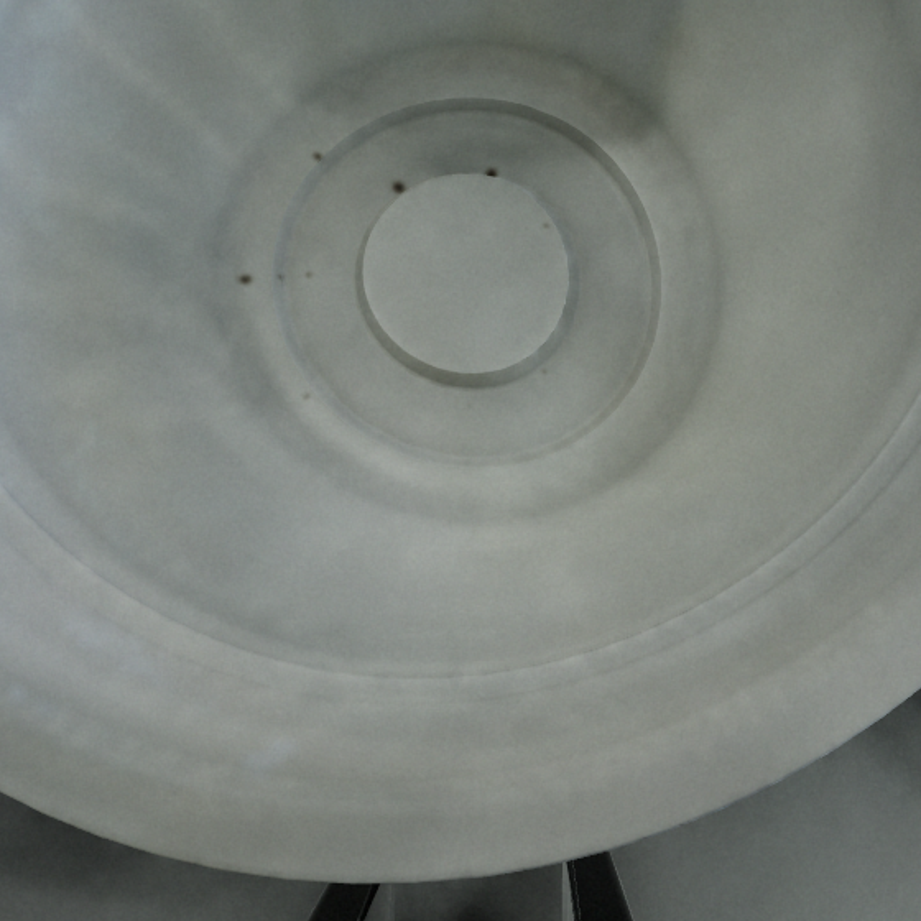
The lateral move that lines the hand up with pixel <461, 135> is 0.4 cm to the left.
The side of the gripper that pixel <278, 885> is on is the left.
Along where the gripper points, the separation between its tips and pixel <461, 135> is 0.6 cm.
